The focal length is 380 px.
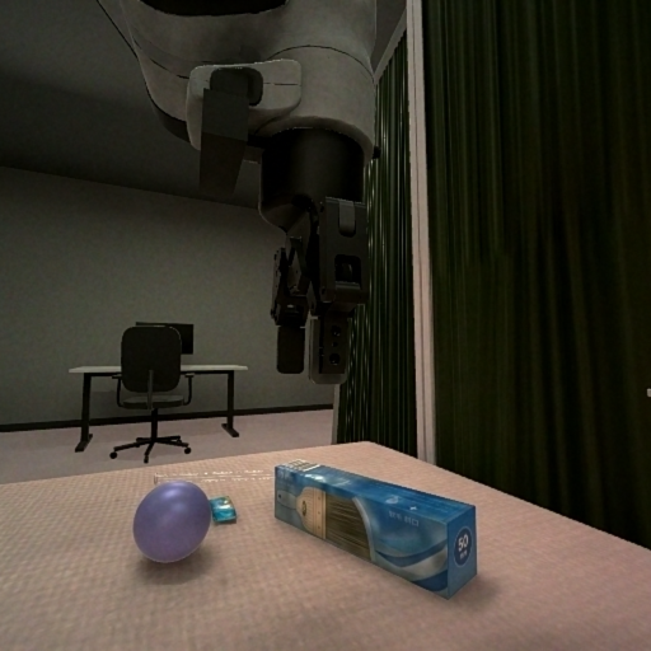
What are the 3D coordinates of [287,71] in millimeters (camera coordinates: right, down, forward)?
(-23, -156, 232)

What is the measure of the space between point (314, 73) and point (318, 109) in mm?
24

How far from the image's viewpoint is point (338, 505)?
0.347 m

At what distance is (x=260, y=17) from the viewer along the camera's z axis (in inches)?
9.21

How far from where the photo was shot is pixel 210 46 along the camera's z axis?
245mm

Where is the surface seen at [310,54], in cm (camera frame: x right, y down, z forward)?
(-0.9, -16.9, 23.4)

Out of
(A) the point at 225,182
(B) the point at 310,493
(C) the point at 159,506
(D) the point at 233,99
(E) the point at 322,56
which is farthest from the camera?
(B) the point at 310,493

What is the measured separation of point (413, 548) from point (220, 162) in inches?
12.34

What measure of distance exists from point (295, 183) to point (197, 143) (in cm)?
8.8

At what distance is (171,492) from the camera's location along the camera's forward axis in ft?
1.049

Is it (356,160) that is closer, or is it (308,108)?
(308,108)

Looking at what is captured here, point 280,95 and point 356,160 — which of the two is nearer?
point 280,95

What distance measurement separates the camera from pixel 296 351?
308 millimetres

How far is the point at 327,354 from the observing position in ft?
0.695

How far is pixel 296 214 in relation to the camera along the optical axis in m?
0.257

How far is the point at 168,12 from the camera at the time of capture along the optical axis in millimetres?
224

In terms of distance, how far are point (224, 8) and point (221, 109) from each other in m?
0.072
